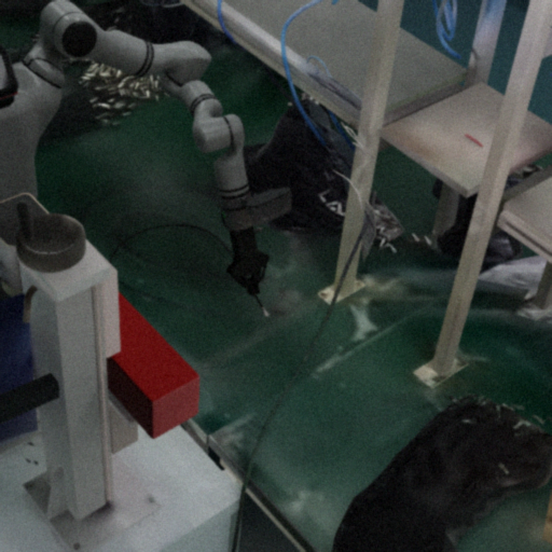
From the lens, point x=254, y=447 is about 5.9 ft away.
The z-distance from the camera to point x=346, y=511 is 5.6 ft.
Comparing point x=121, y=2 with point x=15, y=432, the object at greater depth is point x=121, y=2.
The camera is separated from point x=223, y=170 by 6.2 ft.
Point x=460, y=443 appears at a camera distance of 6.0 ft.
